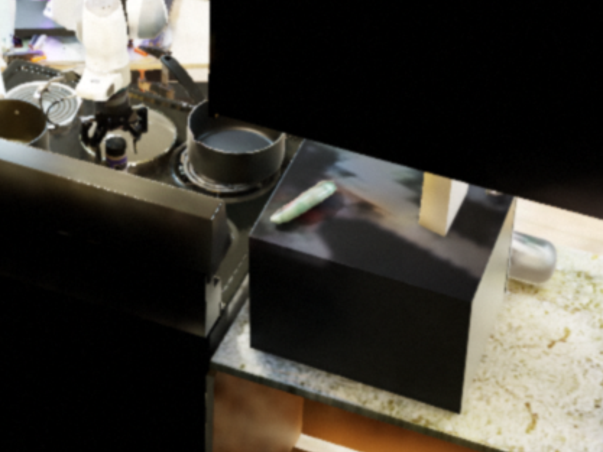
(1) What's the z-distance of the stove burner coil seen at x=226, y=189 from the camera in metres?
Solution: 3.51
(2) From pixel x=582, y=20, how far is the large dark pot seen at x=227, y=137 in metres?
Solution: 1.31
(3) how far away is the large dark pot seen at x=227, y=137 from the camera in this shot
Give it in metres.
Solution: 3.63
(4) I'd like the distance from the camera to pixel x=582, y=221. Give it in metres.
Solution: 4.91
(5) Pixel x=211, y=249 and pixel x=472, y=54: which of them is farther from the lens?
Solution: pixel x=211, y=249
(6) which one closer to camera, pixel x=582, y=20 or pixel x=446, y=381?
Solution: pixel x=582, y=20
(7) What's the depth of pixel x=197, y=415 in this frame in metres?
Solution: 3.38
